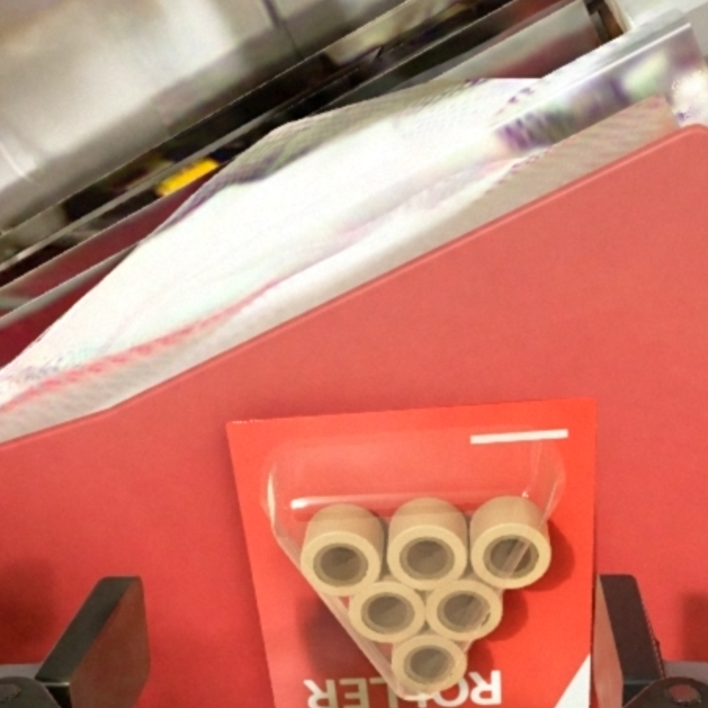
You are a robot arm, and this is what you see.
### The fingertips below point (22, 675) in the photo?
no

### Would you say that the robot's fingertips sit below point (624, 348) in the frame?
yes

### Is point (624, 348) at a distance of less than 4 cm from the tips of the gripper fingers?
no

